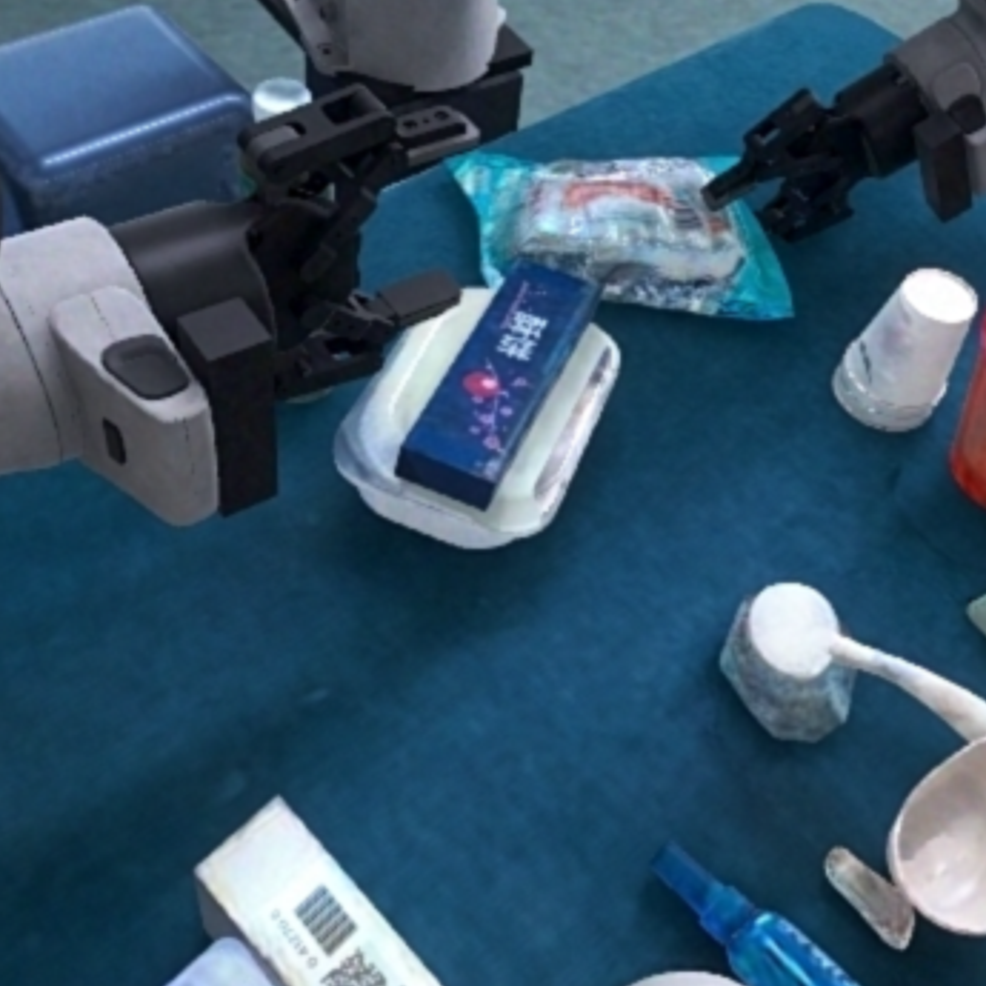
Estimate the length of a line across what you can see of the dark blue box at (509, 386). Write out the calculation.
Physical size ≈ 6.2 cm
Edges: (456, 357), (544, 405)
Size in the image = sqrt((544 - 456)^2 + (405 - 357)^2) = 100 px
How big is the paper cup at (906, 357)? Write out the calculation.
Physical size ≈ 9.8 cm
Edges: (872, 399), (966, 286)
Size in the image = sqrt((966 - 872)^2 + (399 - 286)^2) = 147 px
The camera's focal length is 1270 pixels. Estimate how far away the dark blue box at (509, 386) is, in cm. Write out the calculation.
Distance from the camera = focal length * physical size / size in the image = 1270 * 6.2 / 100 = 78.7 cm
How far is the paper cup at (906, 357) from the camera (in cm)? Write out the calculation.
Distance from the camera = focal length * physical size / size in the image = 1270 * 9.8 / 147 = 84.7 cm
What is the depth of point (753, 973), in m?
0.630
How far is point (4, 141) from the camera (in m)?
0.951
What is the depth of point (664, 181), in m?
0.980
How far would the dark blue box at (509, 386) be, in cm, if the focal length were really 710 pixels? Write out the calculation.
Distance from the camera = focal length * physical size / size in the image = 710 * 6.2 / 100 = 44.0 cm
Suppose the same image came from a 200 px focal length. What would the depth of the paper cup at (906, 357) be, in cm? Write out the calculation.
Distance from the camera = focal length * physical size / size in the image = 200 * 9.8 / 147 = 13.3 cm
